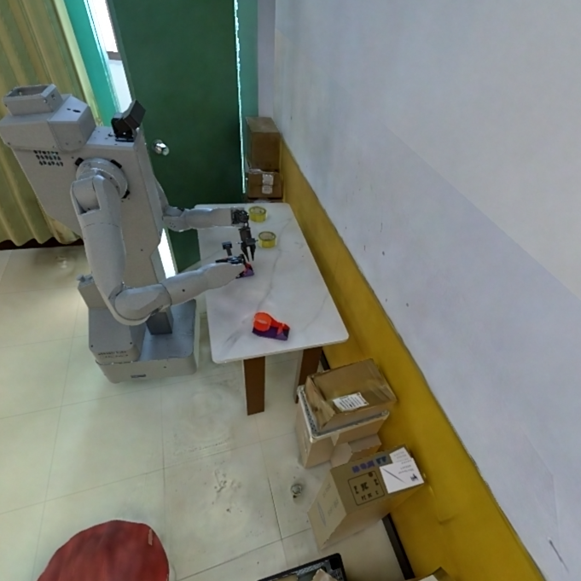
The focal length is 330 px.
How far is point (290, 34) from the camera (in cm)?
191.1
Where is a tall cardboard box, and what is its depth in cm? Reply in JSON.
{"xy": [346, 513], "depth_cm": 111.8}
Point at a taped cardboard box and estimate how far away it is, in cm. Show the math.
Pixel: (347, 393)
Endpoints: (308, 405), (383, 381)
Apparent size = sqrt((383 - 308)**2 + (405 - 381)**2) = 79 px
Actual size ~ 34.6 cm
Distance = focal length * actual size / apparent size = 330 * 34.6 / 79 = 144.5 cm
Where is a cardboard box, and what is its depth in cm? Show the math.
Pixel: (264, 150)
Endpoints: (263, 116), (263, 169)
Apparent size = 169 - 116 = 53 px
Actual size ~ 37.5 cm
Distance = focal length * actual size / apparent size = 330 * 37.5 / 53 = 233.5 cm
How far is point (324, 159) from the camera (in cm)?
173.0
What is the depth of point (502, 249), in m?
0.80
